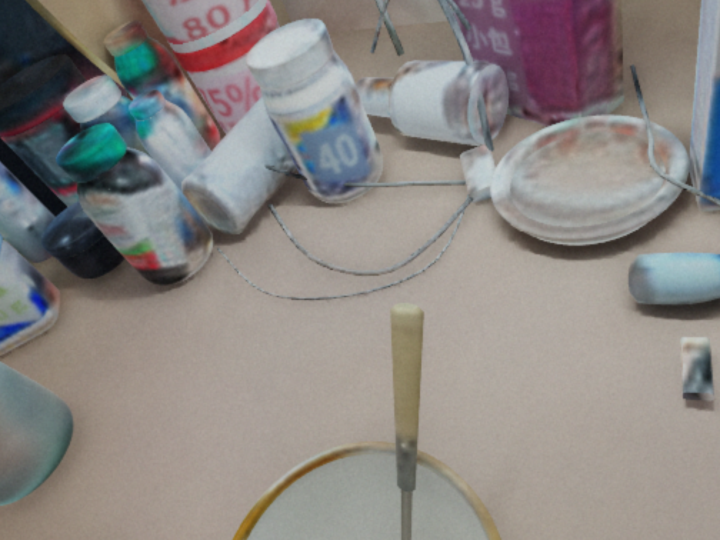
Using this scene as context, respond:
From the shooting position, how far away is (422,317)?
16.0 centimetres

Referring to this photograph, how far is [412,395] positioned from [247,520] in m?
0.073

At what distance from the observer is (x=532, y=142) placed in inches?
13.83

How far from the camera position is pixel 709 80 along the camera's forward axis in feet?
0.808

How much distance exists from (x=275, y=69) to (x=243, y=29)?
14.8cm

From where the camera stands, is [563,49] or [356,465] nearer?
[356,465]

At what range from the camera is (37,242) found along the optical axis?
497 mm

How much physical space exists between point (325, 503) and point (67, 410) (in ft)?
0.726

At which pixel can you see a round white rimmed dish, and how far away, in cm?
(579, 175), 32.4 cm

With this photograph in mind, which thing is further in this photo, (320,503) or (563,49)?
(563,49)

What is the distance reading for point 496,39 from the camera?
0.365m

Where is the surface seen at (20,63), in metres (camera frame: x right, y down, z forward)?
(-0.341, -0.207, 0.569)

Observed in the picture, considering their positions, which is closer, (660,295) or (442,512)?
(442,512)

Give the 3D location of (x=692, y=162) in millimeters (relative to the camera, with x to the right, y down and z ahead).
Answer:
(175, -57, 300)

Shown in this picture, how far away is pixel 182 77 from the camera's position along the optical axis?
49.5cm

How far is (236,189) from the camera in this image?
396mm

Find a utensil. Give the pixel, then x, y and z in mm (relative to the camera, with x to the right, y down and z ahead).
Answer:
(405, 322), at (13, 15, 160)

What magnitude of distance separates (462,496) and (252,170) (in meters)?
0.297

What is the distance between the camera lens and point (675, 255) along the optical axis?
0.828ft
